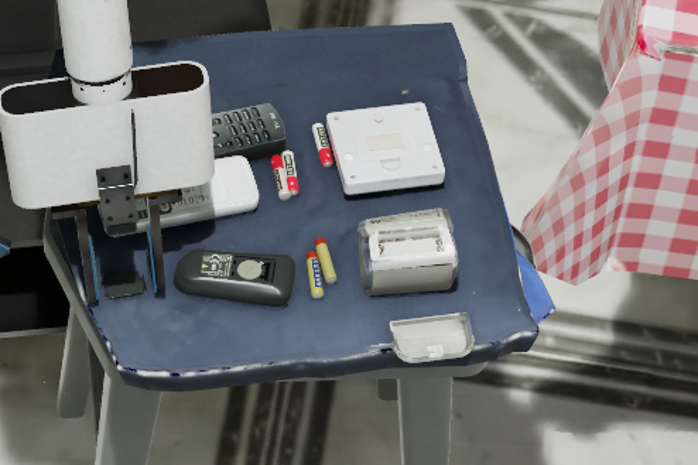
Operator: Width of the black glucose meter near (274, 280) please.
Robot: 0.04 metres
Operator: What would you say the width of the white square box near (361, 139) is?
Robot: 0.09 metres
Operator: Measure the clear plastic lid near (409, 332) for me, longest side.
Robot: 0.06 metres
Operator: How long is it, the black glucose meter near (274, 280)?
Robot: 0.10 metres
